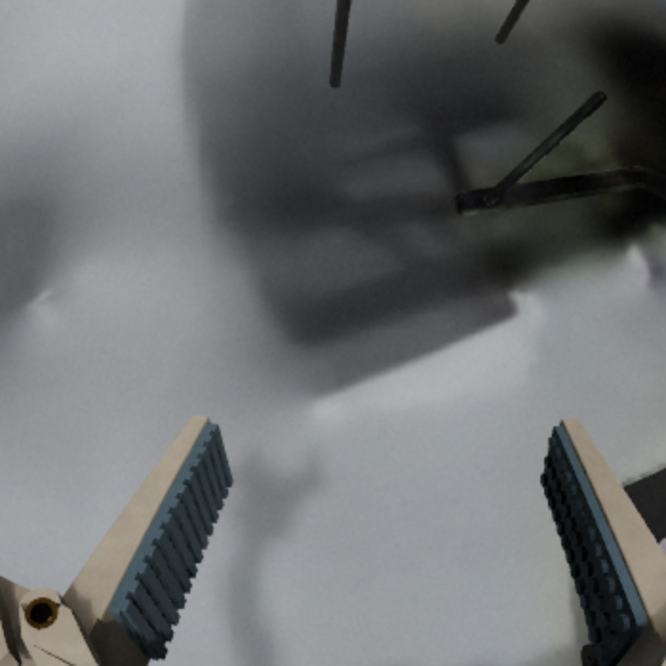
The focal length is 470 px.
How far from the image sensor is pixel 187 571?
90 millimetres

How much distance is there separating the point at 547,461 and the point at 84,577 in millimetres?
98

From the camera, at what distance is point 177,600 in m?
0.082

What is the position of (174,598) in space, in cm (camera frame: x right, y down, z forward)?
(-3.2, 5.3, 8.1)

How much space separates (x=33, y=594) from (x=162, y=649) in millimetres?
27

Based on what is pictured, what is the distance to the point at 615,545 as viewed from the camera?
0.067 metres

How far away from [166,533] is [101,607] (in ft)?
0.068

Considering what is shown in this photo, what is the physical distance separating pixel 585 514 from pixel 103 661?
0.287 feet

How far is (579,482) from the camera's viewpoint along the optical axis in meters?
0.082

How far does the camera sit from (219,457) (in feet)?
0.366

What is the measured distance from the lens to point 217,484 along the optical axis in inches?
4.25

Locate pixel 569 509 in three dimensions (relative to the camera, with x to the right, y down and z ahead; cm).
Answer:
(4.7, 3.9, 8.6)

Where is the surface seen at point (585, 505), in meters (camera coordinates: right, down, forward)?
(0.046, 0.035, 0.078)

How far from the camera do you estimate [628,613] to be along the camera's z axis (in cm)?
5.5

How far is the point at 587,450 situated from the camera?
3.50 inches

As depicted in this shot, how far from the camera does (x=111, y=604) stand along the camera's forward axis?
64 mm

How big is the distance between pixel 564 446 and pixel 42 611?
10.3 cm

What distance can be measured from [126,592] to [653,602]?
8.2 centimetres
